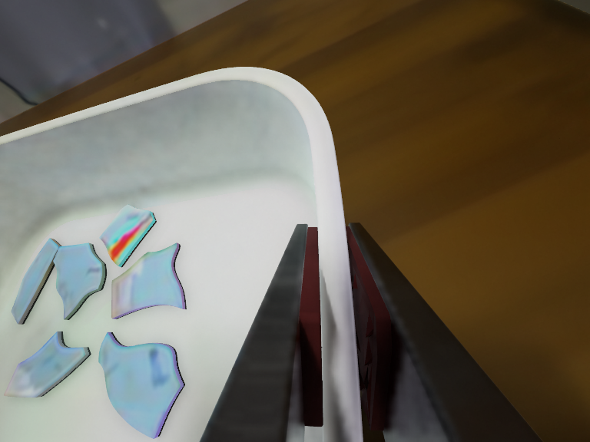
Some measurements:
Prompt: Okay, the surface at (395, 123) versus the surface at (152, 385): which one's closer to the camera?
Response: The surface at (152, 385)

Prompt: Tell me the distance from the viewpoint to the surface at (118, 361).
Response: 11.7 centimetres

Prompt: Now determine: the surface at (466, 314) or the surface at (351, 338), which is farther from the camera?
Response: The surface at (466, 314)

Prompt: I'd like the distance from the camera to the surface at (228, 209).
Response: 14.3 centimetres

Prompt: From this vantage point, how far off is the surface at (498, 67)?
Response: 18.3 centimetres

